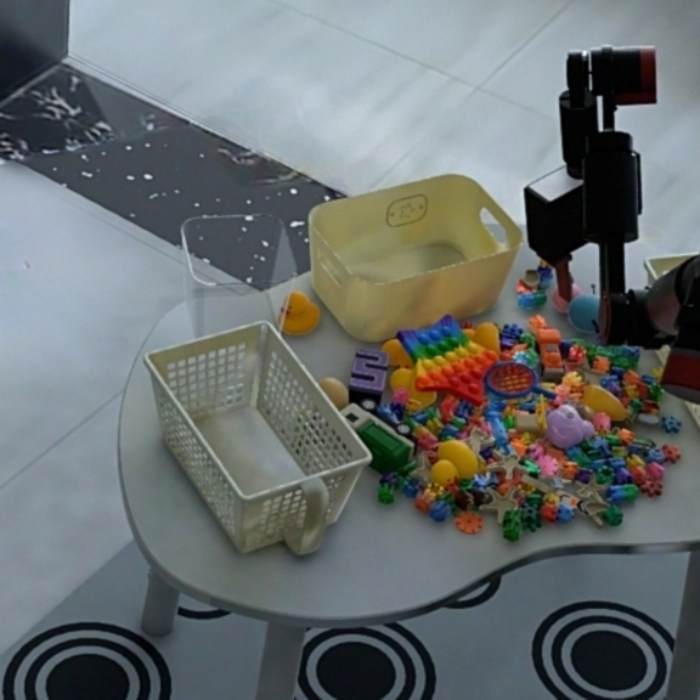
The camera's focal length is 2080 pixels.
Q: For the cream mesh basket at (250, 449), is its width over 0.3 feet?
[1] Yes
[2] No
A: 1
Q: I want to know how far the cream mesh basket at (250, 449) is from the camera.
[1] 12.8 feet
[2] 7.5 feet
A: 2
